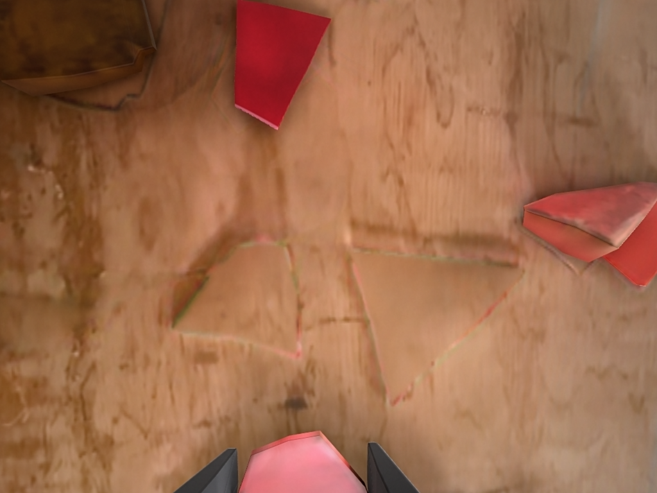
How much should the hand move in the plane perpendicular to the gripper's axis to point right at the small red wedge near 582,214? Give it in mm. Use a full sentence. Lining the jaws up with the small red wedge near 582,214 requires a translation of 106 millimetres to the right and 79 millimetres up.
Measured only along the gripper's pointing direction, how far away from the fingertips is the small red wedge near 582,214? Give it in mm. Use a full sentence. For the fingertips to be even with the small red wedge near 582,214, the arm must advance 27 millimetres.
